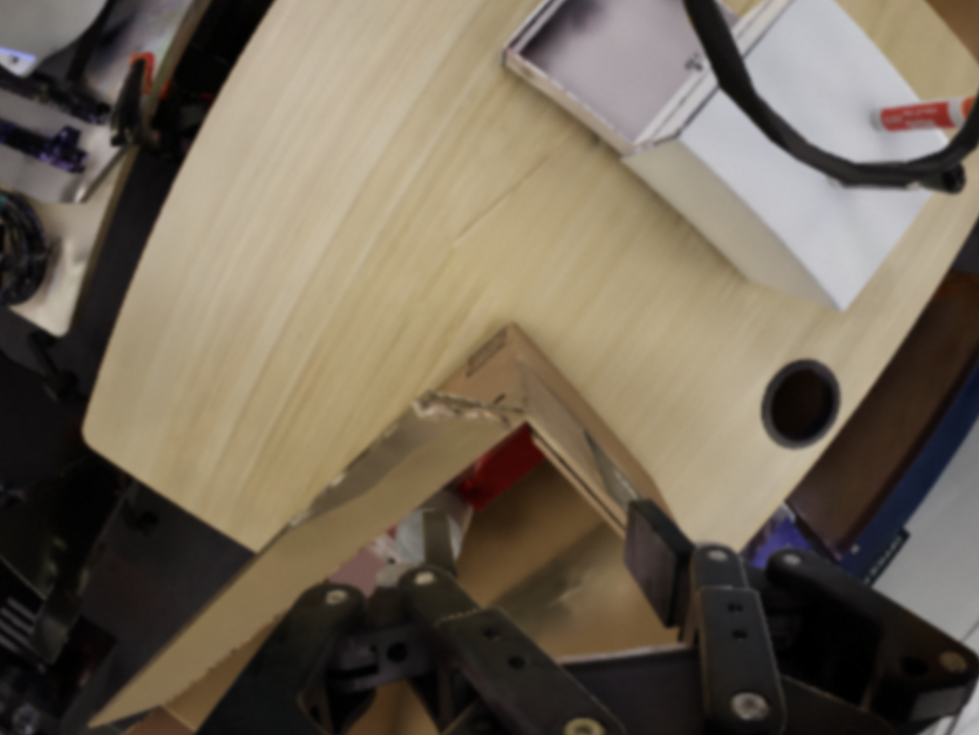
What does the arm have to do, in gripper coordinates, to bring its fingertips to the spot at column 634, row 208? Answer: The fingertips will meet the spot at column 634, row 208 after a gripper-frame move of 15 cm right, 14 cm up and 34 cm forward.
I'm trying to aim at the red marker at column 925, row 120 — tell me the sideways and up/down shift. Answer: Getting the TCP in line with the red marker at column 925, row 120 takes 25 cm right and 19 cm up.
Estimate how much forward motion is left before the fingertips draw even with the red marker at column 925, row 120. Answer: The forward distance from the fingertips along the approach axis to the red marker at column 925, row 120 is 10 cm.
